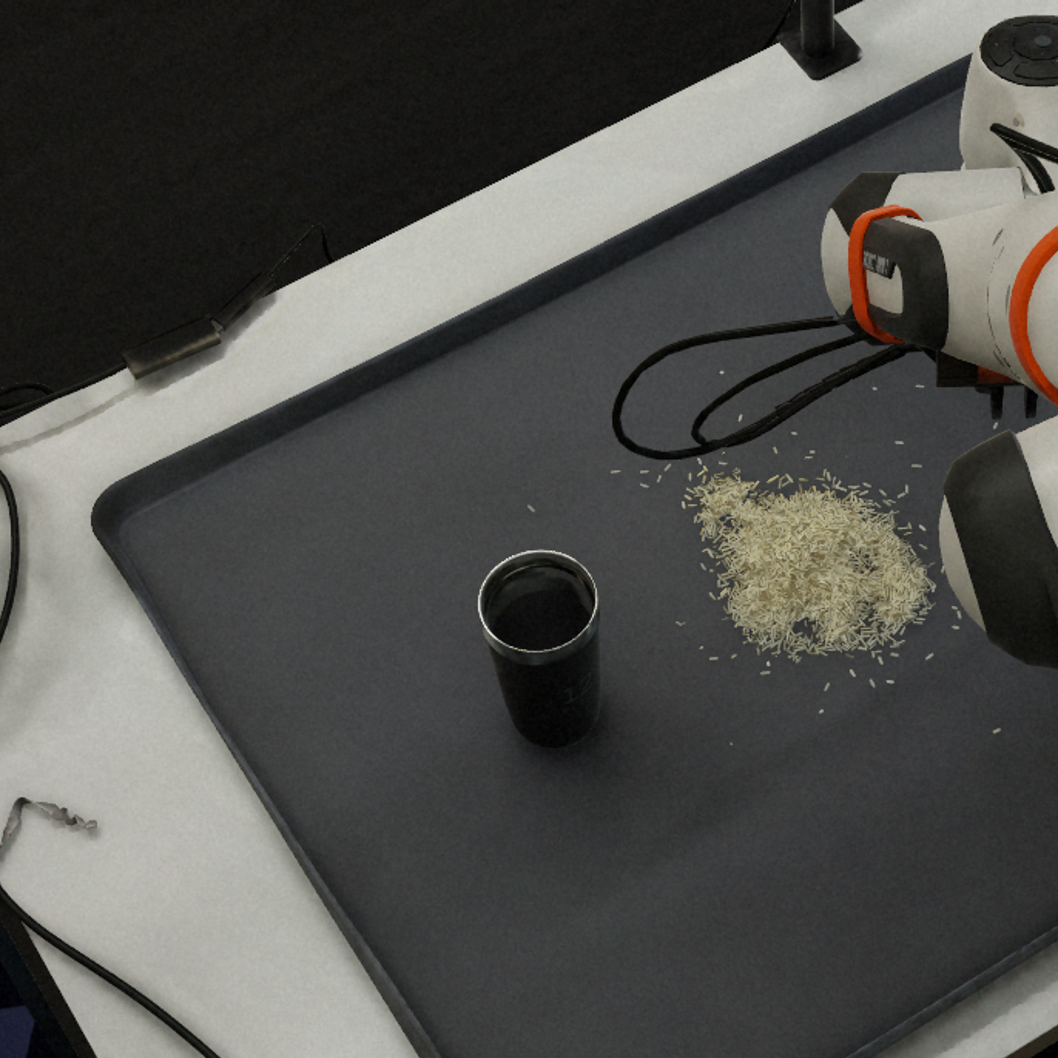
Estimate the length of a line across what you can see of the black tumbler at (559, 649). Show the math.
Actual size ≈ 6.9 cm
Edge pixels: (490, 651), (599, 648)
Size in the image = sqrt((599 - 490)^2 + (651 - 648)^2) = 109 px
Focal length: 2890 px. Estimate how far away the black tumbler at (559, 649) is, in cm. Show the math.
Distance from the camera = focal length * actual size / size in the image = 2890 * 6.9 / 109 = 182.9 cm
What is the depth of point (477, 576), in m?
1.93
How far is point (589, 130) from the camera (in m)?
3.10
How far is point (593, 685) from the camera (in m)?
1.81
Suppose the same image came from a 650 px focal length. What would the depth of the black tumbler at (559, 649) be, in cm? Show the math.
Distance from the camera = focal length * actual size / size in the image = 650 * 6.9 / 109 = 41.1 cm
